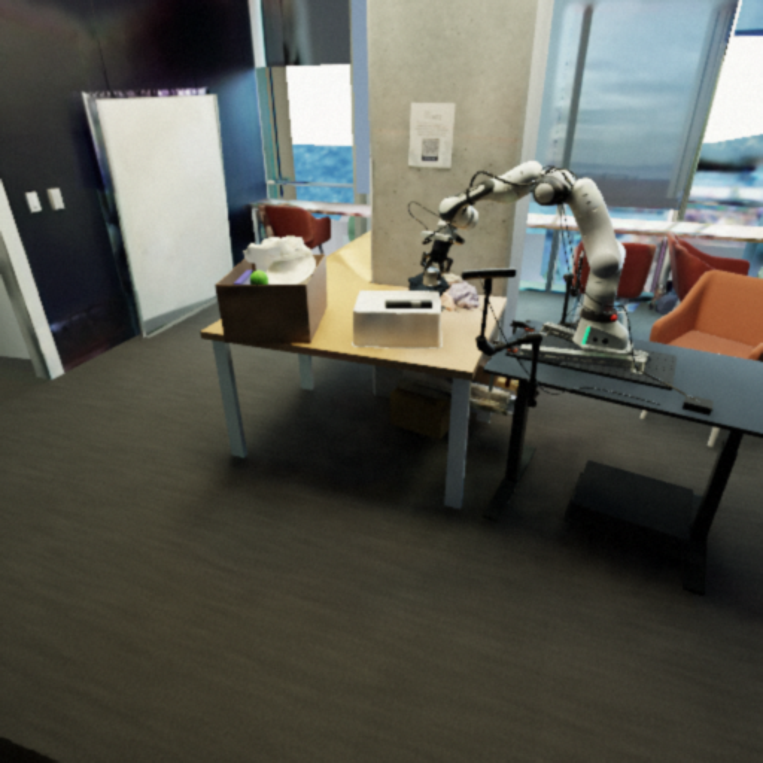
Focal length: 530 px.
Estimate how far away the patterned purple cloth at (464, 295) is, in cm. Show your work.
Actual size ≈ 17.4 cm
Opposite edges: (450, 288), (479, 303)
Size in pixels = √((479 − 450)² + (303 − 288)²) = 33 px
Distance from the camera = focal length × actual size / size in pixels = 530 × 17.4 / 33 = 279.5 cm
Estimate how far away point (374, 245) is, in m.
2.911
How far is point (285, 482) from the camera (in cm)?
260.9
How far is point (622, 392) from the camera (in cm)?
187.4
